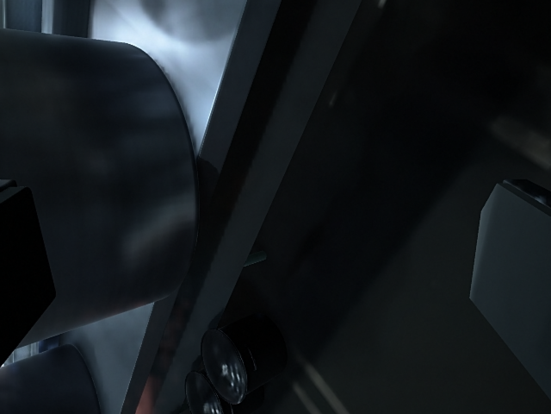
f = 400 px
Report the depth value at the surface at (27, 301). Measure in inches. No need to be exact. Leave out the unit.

3

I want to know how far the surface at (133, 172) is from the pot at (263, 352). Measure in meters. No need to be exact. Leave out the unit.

1.26

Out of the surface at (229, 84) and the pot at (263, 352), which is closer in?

surface at (229, 84)

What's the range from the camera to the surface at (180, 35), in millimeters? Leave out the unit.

432

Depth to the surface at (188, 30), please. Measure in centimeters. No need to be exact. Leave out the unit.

42

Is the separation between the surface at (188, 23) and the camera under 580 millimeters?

Yes.

